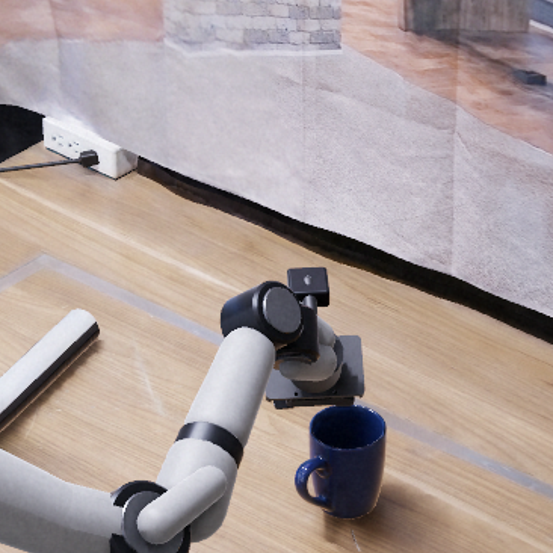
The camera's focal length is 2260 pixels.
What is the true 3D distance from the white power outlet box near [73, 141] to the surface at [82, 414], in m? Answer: 0.58
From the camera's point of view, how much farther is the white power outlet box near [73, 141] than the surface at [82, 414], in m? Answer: 0.47
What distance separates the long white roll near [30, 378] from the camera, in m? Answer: 2.64
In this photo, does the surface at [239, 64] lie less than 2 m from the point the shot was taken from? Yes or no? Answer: no
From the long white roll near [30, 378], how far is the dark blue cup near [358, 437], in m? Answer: 0.41
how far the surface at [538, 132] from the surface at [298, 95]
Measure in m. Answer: 0.35
